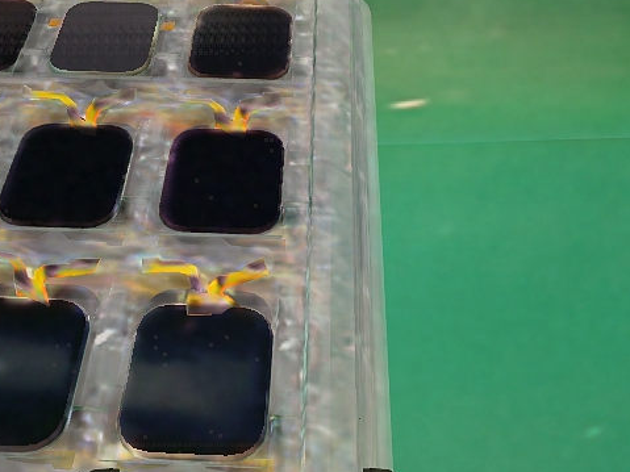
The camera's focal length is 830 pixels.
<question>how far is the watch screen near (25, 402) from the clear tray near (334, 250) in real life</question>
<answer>9 centimetres</answer>
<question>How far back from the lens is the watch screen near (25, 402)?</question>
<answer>20 centimetres</answer>
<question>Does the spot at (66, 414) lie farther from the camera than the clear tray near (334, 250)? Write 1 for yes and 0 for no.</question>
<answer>0</answer>
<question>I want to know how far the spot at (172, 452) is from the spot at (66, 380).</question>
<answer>3 centimetres</answer>
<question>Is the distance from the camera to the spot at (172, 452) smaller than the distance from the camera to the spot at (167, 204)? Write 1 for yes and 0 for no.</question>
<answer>1</answer>
